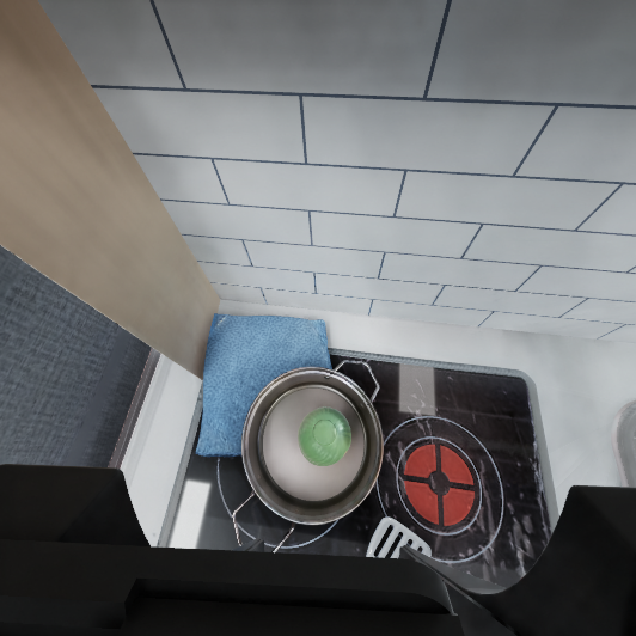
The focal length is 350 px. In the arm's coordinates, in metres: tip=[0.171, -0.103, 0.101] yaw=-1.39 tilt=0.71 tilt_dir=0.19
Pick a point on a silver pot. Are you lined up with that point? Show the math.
Silver pot: pixel (277, 465)
Where the gripper would land, going straight down: (330, 518)
Gap right in the image ≈ -0.040 m
Gap up in the image ≈ 0.029 m
Image right, in the arm's axes = (cos(yaw), sin(yaw)) = (cos(-1.39), sin(-1.39)) = (0.180, -0.984)
Image up, in the arm's axes = (-sin(yaw), cos(yaw)) = (0.984, 0.180)
Move = gap right × image right + gap up × image up = -0.040 × (0.180, -0.984) + 0.029 × (0.984, 0.180) = (0.021, 0.045) m
New position = tip + move = (0.171, -0.103) + (0.021, 0.045) = (0.192, -0.058) m
Distance to move = √(0.021² + 0.045²) = 0.050 m
Lined up (within 0.02 m)? 0.050 ≥ 0.02, so no
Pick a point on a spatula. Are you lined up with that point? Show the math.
Spatula: pixel (383, 524)
Where the gripper would land, going straight down: (330, 518)
Gap right in the image ≈ 0.036 m
Gap up in the image ≈ -0.004 m
Image right, in the arm's axes = (cos(yaw), sin(yaw)) = (cos(-1.39), sin(-1.39)) = (0.180, -0.984)
Image up, in the arm's axes = (-sin(yaw), cos(yaw)) = (0.984, 0.180)
Move = gap right × image right + gap up × image up = 0.036 × (0.180, -0.984) + (-0.004) × (0.984, 0.180) = (0.003, -0.036) m
New position = tip + move = (0.171, -0.103) + (0.003, -0.036) = (0.174, -0.139) m
Distance to move = √(0.003² + (-0.036)²) = 0.036 m
Lined up (within 0.02 m)? 0.036 ≥ 0.02, so no
